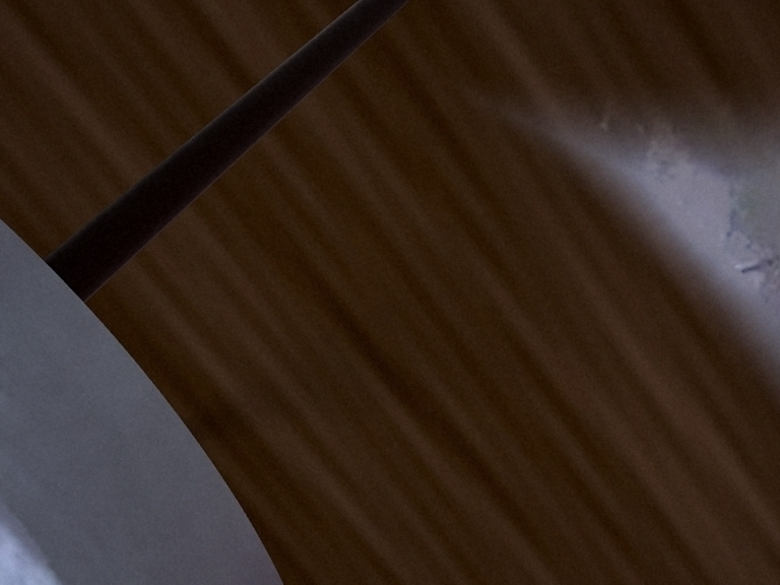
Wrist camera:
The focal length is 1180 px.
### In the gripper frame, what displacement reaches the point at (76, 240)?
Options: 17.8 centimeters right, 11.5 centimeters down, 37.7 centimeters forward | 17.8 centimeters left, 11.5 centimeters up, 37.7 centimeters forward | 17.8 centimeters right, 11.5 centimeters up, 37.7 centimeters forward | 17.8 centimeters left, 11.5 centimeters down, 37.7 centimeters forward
17.8 centimeters left, 11.5 centimeters down, 37.7 centimeters forward

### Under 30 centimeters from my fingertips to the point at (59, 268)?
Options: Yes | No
No

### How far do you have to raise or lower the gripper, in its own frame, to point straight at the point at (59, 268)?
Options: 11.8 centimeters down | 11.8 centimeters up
11.8 centimeters down

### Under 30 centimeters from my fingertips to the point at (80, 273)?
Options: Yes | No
No

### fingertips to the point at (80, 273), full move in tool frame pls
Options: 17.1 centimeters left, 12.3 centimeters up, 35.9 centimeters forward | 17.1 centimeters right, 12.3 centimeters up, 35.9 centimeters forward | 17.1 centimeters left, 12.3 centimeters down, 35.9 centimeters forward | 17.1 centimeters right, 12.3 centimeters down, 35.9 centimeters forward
17.1 centimeters left, 12.3 centimeters down, 35.9 centimeters forward

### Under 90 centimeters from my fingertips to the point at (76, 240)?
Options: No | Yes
Yes

